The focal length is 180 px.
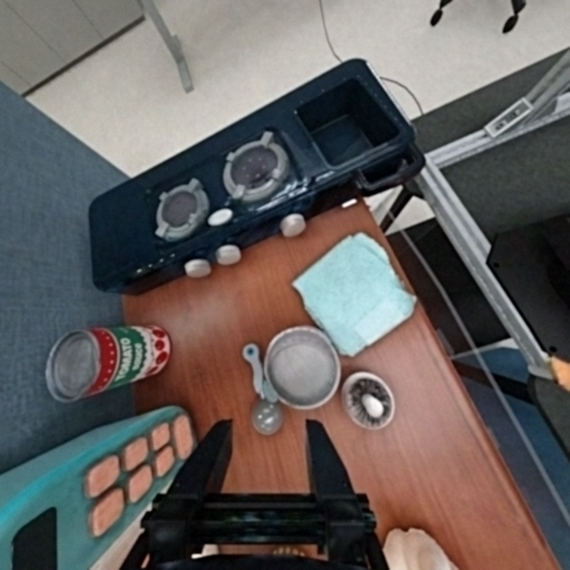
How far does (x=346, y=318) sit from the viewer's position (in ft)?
0.64

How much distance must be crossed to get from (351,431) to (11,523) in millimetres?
230

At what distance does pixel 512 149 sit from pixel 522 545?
0.42m

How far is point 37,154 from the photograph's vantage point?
25.2 cm

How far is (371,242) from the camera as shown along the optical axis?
0.21 meters

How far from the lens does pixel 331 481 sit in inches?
3.24

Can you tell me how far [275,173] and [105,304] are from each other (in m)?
0.31

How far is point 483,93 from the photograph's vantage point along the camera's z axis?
26.0cm

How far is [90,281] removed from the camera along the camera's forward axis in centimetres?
25.6

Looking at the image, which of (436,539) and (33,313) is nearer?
(436,539)

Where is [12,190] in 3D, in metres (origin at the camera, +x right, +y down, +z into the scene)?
(-0.330, -0.115, 0.214)

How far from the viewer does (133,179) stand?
0.25 metres

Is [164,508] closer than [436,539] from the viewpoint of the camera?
Yes

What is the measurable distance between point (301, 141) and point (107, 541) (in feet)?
1.23

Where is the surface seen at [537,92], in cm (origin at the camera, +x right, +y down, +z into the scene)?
(28.3, -21.6, 19.8)

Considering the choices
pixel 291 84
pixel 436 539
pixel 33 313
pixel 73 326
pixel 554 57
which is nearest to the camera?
pixel 436 539

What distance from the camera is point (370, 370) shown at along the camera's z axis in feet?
0.62

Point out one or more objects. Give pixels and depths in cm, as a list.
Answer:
- light turquoise folded cloth [353, 295]: 19.8 cm
- grey round utensil [266, 411]: 18.6 cm
- dark navy toy stove [335, 146]: 23.4 cm
